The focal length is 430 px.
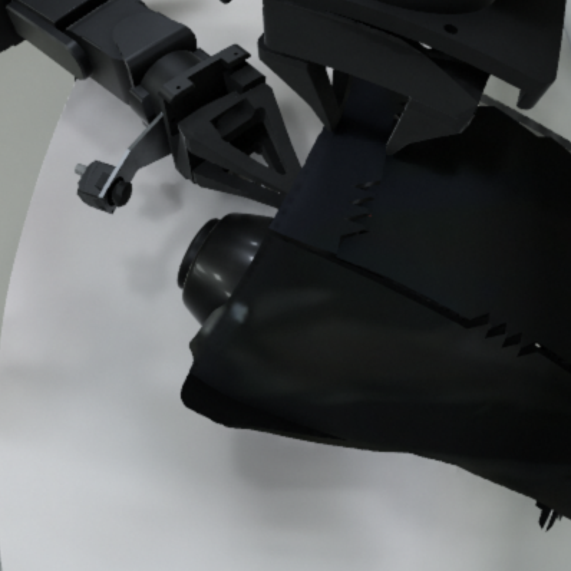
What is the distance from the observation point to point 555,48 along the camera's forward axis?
92 mm

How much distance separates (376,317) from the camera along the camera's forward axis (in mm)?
184

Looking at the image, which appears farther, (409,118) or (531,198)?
(531,198)

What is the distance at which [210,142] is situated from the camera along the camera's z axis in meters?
0.25

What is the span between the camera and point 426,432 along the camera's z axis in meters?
0.21

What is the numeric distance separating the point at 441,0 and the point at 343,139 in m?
0.11

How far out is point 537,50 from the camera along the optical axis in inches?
3.59

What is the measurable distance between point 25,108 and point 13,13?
133.5 cm

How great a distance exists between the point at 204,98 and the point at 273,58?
6.44 inches

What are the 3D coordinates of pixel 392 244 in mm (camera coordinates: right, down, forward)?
(47, -19, 185)

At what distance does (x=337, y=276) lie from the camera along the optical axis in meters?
0.18

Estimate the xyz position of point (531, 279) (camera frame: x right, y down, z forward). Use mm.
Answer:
(116, -6, 179)

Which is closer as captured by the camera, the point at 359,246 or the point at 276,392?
the point at 359,246

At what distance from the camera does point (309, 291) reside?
0.19 metres

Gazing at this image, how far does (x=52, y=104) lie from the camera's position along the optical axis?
1322 mm

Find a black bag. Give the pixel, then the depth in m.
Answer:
(455, 343), 0.178 m

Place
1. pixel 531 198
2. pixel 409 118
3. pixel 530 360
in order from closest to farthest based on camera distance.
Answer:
pixel 409 118, pixel 530 360, pixel 531 198

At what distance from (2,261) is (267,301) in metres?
1.33
